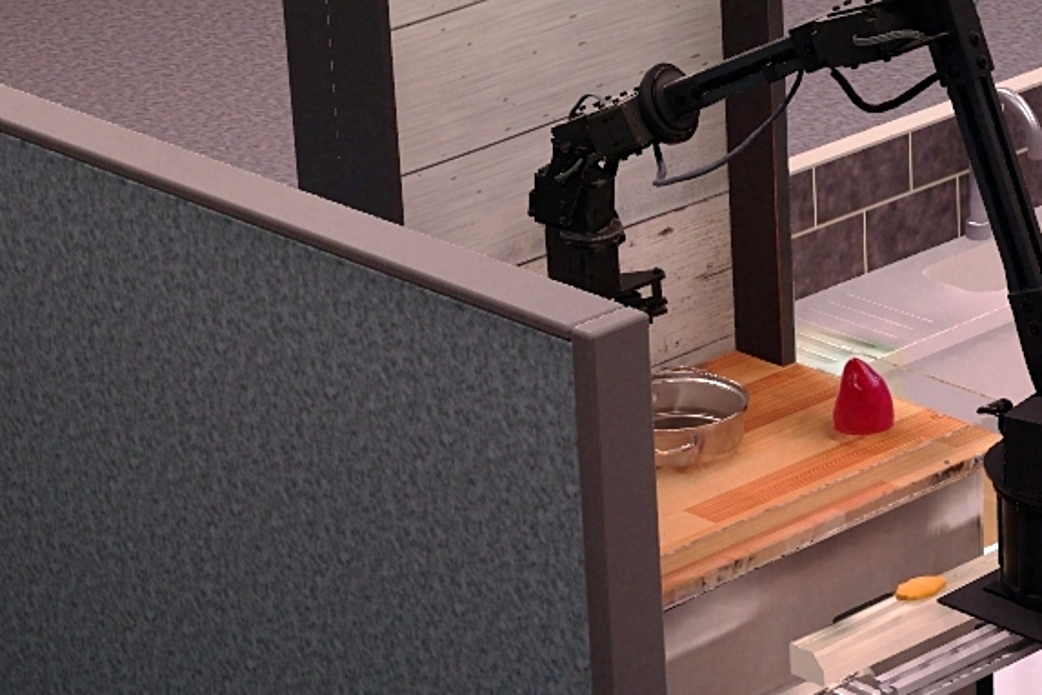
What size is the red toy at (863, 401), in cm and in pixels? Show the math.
True size ≈ 4.9 cm
Edges: (863, 360), (863, 434)
Size in the image = 434 − 360 = 74 px
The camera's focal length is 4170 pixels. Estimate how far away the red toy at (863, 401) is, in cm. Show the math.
Depth = focal length × true size ÷ size in the image = 4170 × 4.9 ÷ 74 = 276.1 cm
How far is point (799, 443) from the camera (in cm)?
274.7
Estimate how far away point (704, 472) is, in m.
2.71
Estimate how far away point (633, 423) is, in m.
2.28
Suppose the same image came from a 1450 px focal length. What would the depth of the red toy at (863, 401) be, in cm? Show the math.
Depth = focal length × true size ÷ size in the image = 1450 × 4.9 ÷ 74 = 96.0 cm
